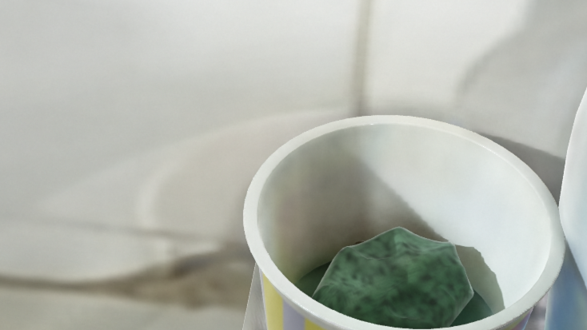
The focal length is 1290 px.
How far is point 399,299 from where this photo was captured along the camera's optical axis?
47.6 cm

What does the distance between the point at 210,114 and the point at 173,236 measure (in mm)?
75

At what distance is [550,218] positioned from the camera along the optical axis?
1.494 feet

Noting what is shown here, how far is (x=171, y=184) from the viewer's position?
0.553m

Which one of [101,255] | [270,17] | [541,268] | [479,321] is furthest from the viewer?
[101,255]

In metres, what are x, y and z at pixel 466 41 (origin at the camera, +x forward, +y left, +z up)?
(0.484, -0.065, 0.046)

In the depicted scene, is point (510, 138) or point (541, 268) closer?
point (541, 268)

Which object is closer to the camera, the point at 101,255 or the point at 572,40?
the point at 572,40

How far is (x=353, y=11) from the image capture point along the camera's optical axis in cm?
48.2

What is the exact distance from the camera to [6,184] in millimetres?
566

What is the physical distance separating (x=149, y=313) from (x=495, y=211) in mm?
194

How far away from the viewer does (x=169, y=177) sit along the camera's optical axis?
550 mm

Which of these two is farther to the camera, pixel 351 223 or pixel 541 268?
pixel 351 223

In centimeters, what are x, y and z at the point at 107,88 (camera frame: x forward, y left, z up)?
(52.2, 7.5, 3.1)

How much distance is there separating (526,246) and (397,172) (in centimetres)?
6.0

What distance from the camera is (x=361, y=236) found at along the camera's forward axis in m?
0.522

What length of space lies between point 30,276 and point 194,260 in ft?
0.269

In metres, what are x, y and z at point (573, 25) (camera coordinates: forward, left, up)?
(0.473, -0.102, 0.051)

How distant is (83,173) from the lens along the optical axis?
0.556 m

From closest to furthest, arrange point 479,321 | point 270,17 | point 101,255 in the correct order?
point 479,321 → point 270,17 → point 101,255

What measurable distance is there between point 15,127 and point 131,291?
0.340 feet

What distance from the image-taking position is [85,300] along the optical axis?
2.002 ft

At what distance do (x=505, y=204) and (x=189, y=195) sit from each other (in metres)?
0.143
